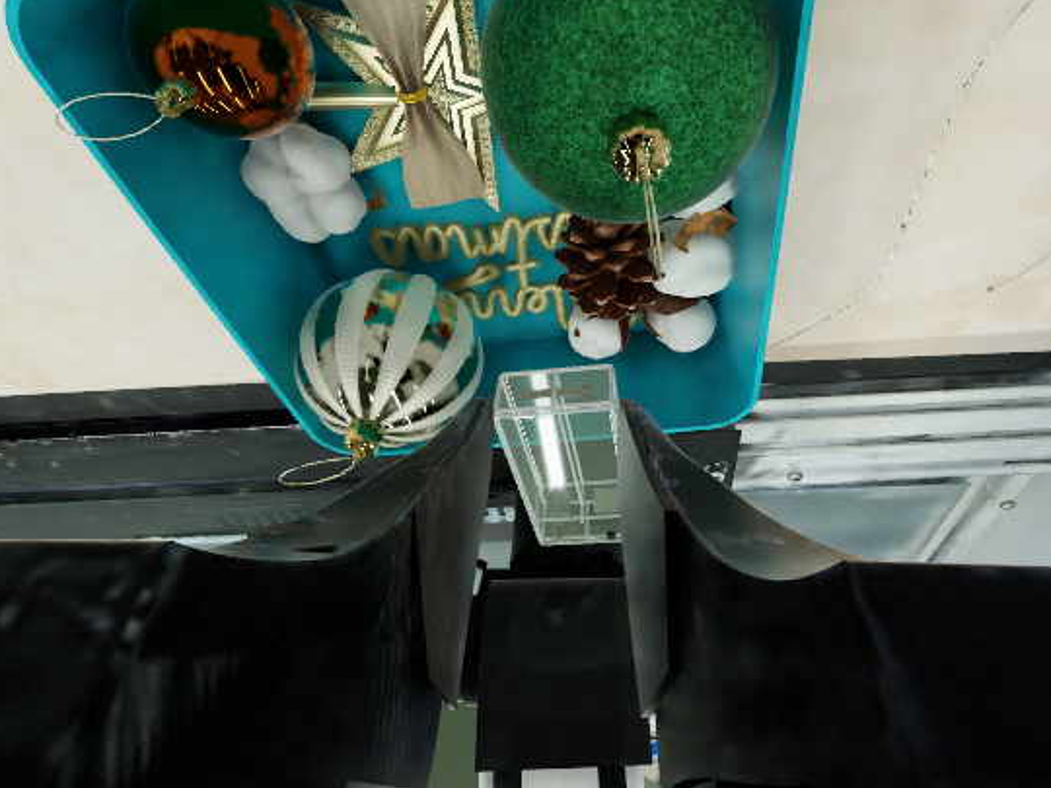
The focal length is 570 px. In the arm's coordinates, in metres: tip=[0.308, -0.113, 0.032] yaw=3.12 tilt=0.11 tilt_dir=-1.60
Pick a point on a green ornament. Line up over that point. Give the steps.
Green ornament: pixel (619, 8)
Spot straight below the gripper: (563, 181)
Error right in the image ≈ 0.012 m
Error up in the image ≈ 0.077 m
Image right, in the arm's axes = (cos(yaw), sin(yaw)) = (cos(3.12), sin(3.12)) = (-1.000, 0.022)
Image up, in the arm's axes = (-sin(yaw), cos(yaw)) = (-0.022, -1.000)
Move = error right × image right + error up × image up = 0.012 × (-1.000, 0.022) + 0.077 × (-0.022, -1.000) = (-0.014, -0.077) m
New position = tip + move = (0.308, -0.113) + (-0.014, -0.077) = (0.294, -0.190) m
Length of the move = √((-0.014)² + (-0.077)²) = 0.078 m
Lined up before moving (within 0.02 m)? 0.078 ≥ 0.02, so no
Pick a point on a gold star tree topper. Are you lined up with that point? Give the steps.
Gold star tree topper: pixel (456, 80)
Spot straight below the gripper: (563, 181)
Error right in the image ≈ -0.035 m
Error up in the image ≈ 0.038 m
Image right, in the arm's axes = (cos(yaw), sin(yaw)) = (cos(3.12), sin(3.12)) = (-1.000, 0.022)
Image up, in the arm's axes = (-sin(yaw), cos(yaw)) = (-0.022, -1.000)
Move = error right × image right + error up × image up = -0.035 × (-1.000, 0.022) + 0.038 × (-0.022, -1.000) = (0.034, -0.039) m
New position = tip + move = (0.308, -0.113) + (0.034, -0.039) = (0.342, -0.152) m
Length of the move = √(0.034² + (-0.039)²) = 0.052 m
Lined up (within 0.02 m)? 0.052 ≥ 0.02, so no
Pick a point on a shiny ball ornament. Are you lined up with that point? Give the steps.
Shiny ball ornament: pixel (248, 82)
Spot straight below the gripper: (563, 181)
Error right in the image ≈ -0.083 m
Error up in the image ≈ 0.050 m
Image right, in the arm's axes = (cos(yaw), sin(yaw)) = (cos(3.12), sin(3.12)) = (-1.000, 0.022)
Image up, in the arm's axes = (-sin(yaw), cos(yaw)) = (-0.022, -1.000)
Move = error right × image right + error up × image up = -0.083 × (-1.000, 0.022) + 0.050 × (-0.022, -1.000) = (0.082, -0.052) m
New position = tip + move = (0.308, -0.113) + (0.082, -0.052) = (0.390, -0.165) m
Length of the move = √(0.082² + (-0.052)²) = 0.097 m
Lined up (within 0.02 m)? 0.097 ≥ 0.02, so no
